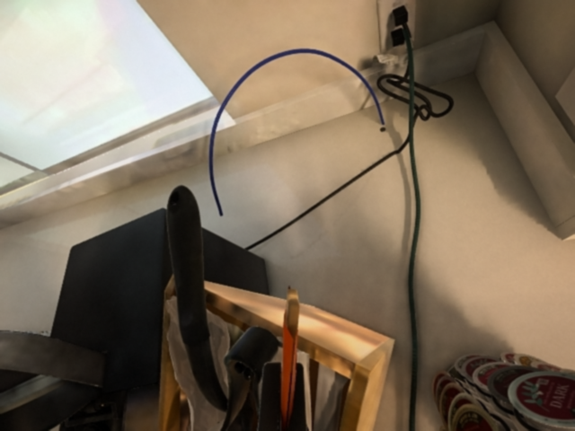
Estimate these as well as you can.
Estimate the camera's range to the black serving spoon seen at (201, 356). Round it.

18cm.

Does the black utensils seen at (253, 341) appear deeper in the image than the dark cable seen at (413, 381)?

No.

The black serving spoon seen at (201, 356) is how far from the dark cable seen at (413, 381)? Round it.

40cm.

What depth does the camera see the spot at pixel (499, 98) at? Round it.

53cm.

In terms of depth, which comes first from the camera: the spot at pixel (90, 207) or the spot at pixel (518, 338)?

The spot at pixel (518, 338).

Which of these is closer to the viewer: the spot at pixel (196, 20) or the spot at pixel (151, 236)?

The spot at pixel (151, 236).

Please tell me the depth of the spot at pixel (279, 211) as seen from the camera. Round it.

69cm.

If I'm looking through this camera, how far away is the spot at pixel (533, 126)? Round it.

45cm.

